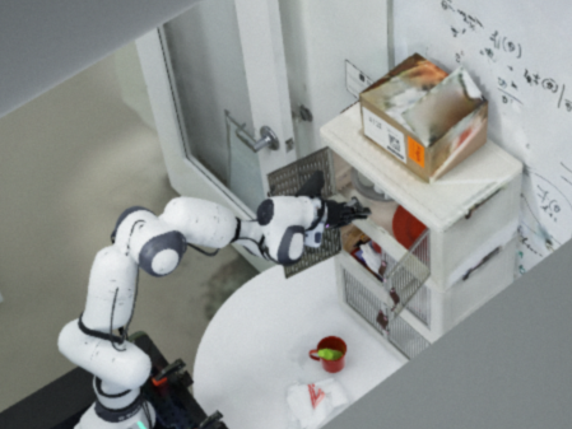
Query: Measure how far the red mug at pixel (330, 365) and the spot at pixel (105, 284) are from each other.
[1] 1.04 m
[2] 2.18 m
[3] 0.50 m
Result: [1]
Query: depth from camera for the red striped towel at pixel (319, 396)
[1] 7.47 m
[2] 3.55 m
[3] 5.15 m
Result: [2]
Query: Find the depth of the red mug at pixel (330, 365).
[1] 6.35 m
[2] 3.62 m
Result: [2]
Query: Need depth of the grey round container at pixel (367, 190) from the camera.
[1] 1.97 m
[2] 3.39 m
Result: [2]
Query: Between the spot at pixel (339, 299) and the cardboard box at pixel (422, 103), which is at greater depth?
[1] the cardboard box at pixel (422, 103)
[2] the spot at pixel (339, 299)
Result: [2]
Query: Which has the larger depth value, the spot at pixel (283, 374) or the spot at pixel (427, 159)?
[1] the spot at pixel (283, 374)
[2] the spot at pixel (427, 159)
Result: [1]
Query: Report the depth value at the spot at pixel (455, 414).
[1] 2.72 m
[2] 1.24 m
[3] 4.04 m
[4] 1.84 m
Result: [2]
